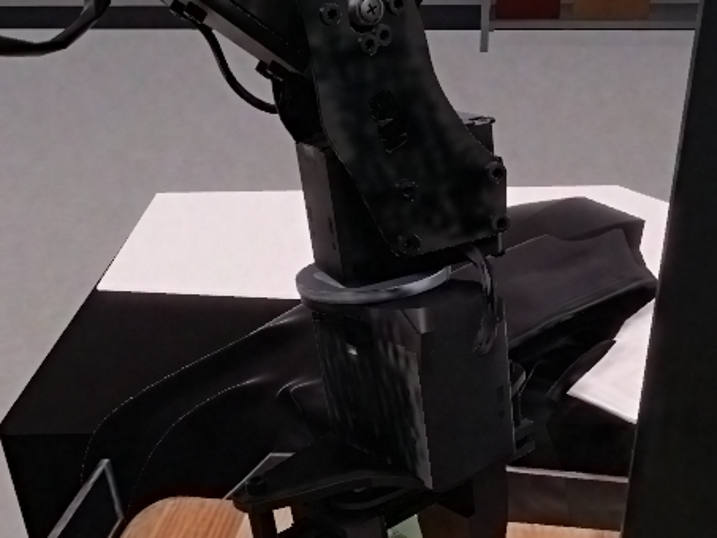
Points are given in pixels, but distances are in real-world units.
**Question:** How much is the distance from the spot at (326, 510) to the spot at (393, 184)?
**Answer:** About 9 centimeters.

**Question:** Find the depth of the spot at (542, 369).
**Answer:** Maybe 56 centimeters.

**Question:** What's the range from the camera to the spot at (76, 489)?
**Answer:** About 57 centimeters.

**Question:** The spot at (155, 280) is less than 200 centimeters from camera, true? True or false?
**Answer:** True.

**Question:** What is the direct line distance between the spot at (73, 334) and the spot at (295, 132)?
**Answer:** Straight line: 47 centimeters.

